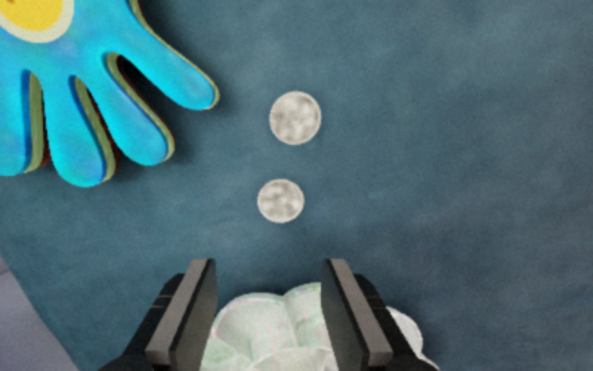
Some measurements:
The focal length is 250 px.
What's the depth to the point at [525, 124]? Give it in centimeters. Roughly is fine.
14

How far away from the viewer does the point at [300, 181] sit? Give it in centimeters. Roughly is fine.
13

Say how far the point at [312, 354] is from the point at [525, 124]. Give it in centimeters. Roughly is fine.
18

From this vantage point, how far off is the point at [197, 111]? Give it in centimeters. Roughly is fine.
11

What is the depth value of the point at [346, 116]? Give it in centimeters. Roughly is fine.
12

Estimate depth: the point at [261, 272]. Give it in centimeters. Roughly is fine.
15

